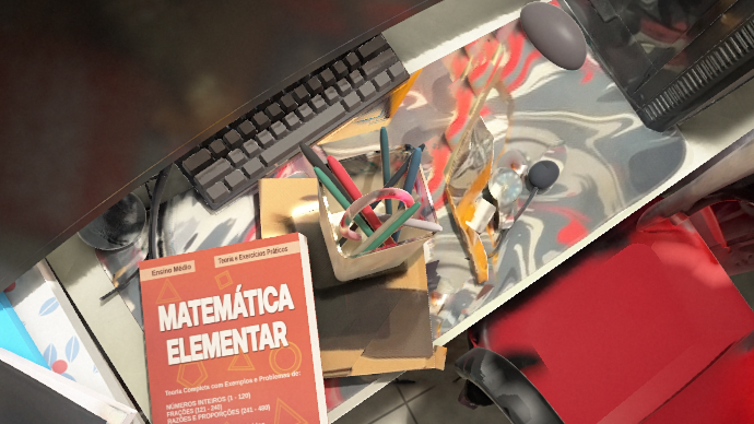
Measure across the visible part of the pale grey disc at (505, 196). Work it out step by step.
Physical span ≈ 7.6 cm
Edge pixels: (505, 167), (505, 229)
Span in the image = 229 - 167 = 62 px
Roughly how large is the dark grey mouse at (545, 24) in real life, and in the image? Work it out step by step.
Physical span ≈ 11.2 cm
Edge pixels: (525, 4), (584, 63)
Span in the image = √((584 - 525)² + (63 - 4)²) = 83 px
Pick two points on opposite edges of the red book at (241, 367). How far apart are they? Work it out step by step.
Physical span ≈ 18.0 cm
Edge pixels: (148, 378), (321, 359)
Span in the image = √((321 - 148)² + (378 - 359)²) = 174 px
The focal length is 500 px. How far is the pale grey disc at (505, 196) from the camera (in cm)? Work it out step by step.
Distance = focal length · physical span / span in the image = 500 · 7.6 / 62 = 61.3 cm
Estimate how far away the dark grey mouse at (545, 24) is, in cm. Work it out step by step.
Distance = focal length · physical span / span in the image = 500 · 11.2 / 83 = 67.5 cm
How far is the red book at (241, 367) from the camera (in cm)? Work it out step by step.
Distance = focal length · physical span / span in the image = 500 · 18.0 / 174 = 51.7 cm
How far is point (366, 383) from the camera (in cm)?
56.1
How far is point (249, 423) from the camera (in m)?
0.481
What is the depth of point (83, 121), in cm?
33.5
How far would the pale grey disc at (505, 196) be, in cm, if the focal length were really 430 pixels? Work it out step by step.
Distance = focal length · physical span / span in the image = 430 · 7.6 / 62 = 52.7 cm
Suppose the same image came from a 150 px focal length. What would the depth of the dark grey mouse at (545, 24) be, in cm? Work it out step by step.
Distance = focal length · physical span / span in the image = 150 · 11.2 / 83 = 20.2 cm
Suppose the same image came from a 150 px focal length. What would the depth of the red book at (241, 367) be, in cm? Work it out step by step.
Distance = focal length · physical span / span in the image = 150 · 18.0 / 174 = 15.5 cm
